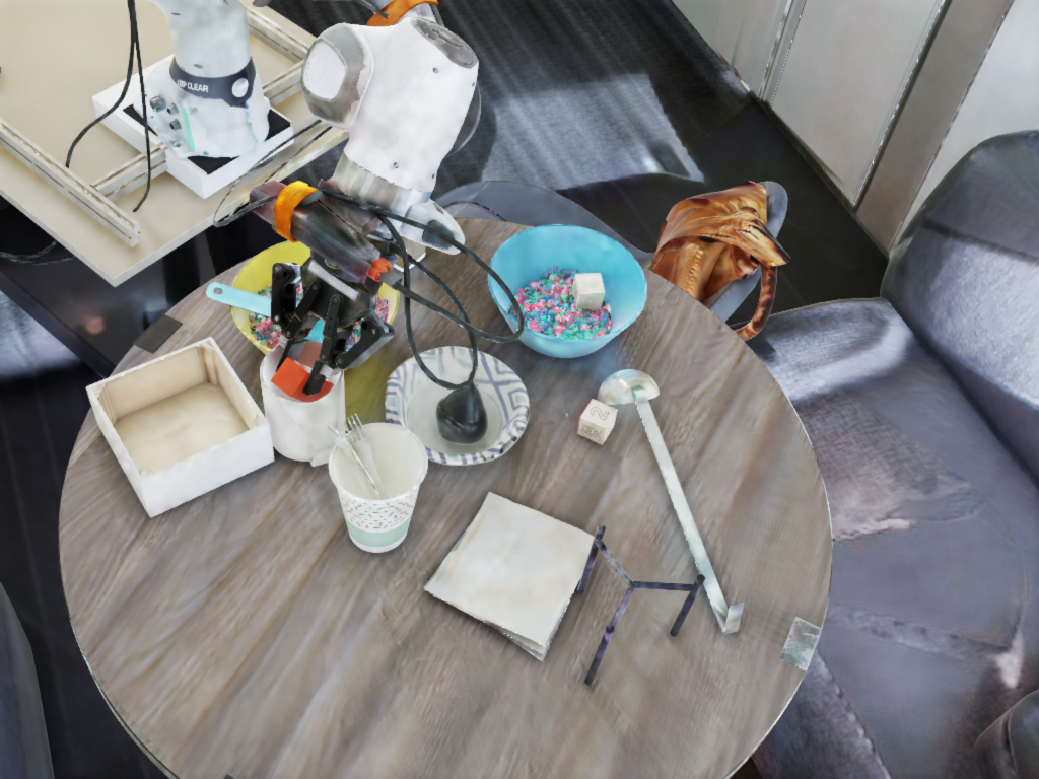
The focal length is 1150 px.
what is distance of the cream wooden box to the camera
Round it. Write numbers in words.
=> One hundred fifteen centimetres
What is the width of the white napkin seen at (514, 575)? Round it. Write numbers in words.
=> Thirteen centimetres
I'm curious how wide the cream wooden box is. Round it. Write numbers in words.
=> Fourteen centimetres
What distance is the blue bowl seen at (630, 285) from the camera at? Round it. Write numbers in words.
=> One hundred twenty-nine centimetres
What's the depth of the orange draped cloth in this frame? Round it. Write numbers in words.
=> One hundred seventy centimetres
